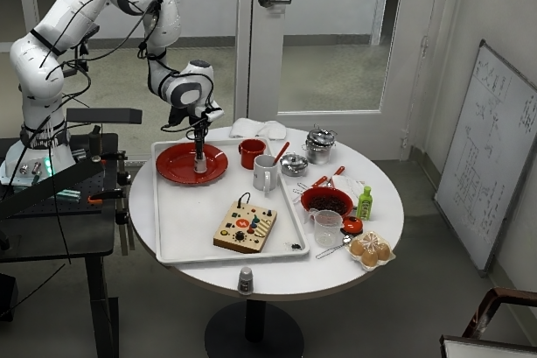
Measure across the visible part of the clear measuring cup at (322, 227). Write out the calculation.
Physical size ≈ 10.5 cm
Edges: (321, 245), (325, 210)
Size in pixels = √((325 − 321)² + (245 − 210)²) = 35 px
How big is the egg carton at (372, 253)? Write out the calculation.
Physical size ≈ 10.3 cm
Edges: (359, 234), (381, 265)
Size in pixels = √((381 − 359)² + (265 − 234)²) = 38 px
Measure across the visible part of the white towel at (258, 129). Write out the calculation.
Physical size ≈ 21.4 cm
Edges: (231, 127), (285, 131)
Size in pixels = √((285 − 231)² + (131 − 127)²) = 54 px
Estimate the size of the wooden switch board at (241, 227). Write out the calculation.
Physical size ≈ 15.0 cm
Edges: (221, 222), (269, 234)
Size in pixels = √((269 − 221)² + (234 − 222)²) = 49 px
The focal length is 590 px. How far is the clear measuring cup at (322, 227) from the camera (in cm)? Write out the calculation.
Depth = focal length × physical size / size in pixels = 590 × 10.5 / 35 = 177.0 cm
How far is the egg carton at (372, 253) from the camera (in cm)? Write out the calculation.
Depth = focal length × physical size / size in pixels = 590 × 10.3 / 38 = 159.9 cm
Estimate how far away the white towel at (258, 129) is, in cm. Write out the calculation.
Depth = focal length × physical size / size in pixels = 590 × 21.4 / 54 = 233.8 cm
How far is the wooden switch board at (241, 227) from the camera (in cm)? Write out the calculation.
Depth = focal length × physical size / size in pixels = 590 × 15.0 / 49 = 180.6 cm
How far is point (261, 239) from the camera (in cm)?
175.6
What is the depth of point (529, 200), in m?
2.381
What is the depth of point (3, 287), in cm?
250.8
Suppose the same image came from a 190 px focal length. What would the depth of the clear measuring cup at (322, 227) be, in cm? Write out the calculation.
Depth = focal length × physical size / size in pixels = 190 × 10.5 / 35 = 57.0 cm
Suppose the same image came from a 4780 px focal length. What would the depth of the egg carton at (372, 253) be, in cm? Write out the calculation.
Depth = focal length × physical size / size in pixels = 4780 × 10.3 / 38 = 1295.6 cm
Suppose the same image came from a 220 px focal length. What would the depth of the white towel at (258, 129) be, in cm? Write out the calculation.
Depth = focal length × physical size / size in pixels = 220 × 21.4 / 54 = 87.2 cm
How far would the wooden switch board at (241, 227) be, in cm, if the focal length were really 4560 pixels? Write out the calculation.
Depth = focal length × physical size / size in pixels = 4560 × 15.0 / 49 = 1395.9 cm
